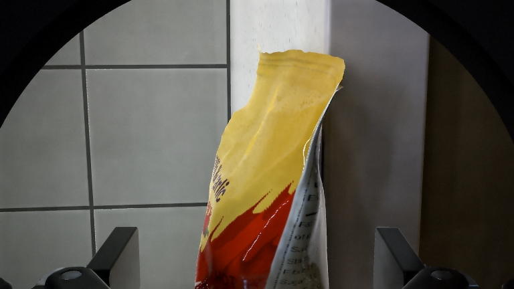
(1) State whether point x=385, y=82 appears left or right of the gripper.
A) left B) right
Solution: B
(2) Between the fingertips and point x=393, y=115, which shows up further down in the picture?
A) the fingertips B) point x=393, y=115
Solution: A
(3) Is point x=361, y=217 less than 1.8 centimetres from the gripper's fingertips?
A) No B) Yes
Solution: A
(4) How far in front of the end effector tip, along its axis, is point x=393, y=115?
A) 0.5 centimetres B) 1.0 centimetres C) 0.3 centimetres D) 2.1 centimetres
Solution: D
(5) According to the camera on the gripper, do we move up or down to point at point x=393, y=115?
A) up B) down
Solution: A
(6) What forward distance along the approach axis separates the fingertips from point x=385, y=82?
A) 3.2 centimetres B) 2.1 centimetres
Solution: B
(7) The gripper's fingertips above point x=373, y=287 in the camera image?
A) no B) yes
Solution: B
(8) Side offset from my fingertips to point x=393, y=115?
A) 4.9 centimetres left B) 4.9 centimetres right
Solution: B
